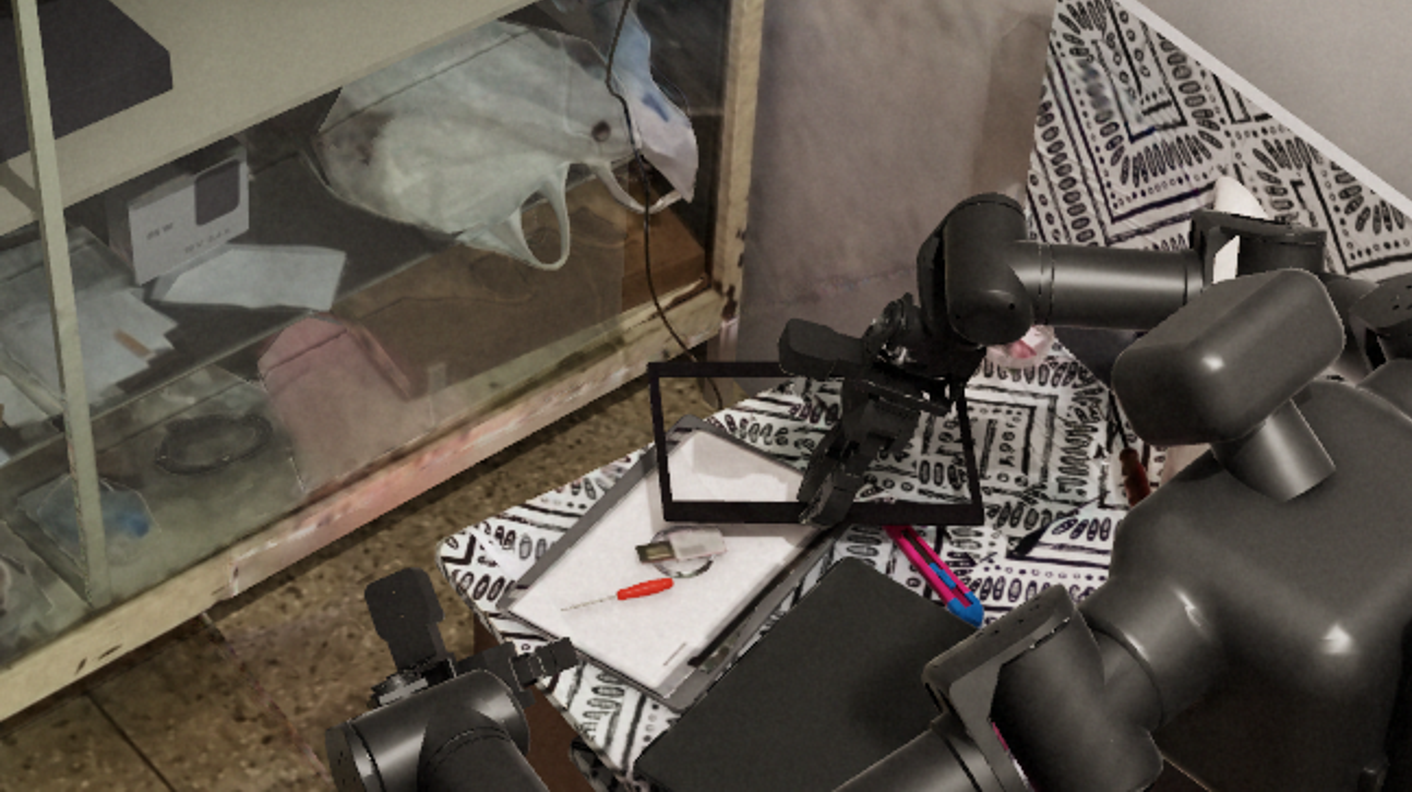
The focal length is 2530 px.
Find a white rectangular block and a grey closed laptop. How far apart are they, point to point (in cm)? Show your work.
White rectangular block: at (664, 550), depth ≈ 246.7 cm
Grey closed laptop: at (769, 605), depth ≈ 244.1 cm
Gap in the image plane ≈ 11.4 cm
Depth gap = 246.7 - 244.1 = 2.6 cm
Total distance = √(gap in the image plane² + depth gap²) = √(11.4² + 2.6²) = 11.7 cm
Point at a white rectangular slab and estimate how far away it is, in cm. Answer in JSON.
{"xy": [603, 631], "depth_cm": 239.5}
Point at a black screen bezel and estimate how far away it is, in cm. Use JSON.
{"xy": [697, 507], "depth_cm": 247.5}
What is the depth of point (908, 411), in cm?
235.2
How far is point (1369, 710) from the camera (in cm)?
168.7
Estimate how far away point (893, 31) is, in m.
3.04
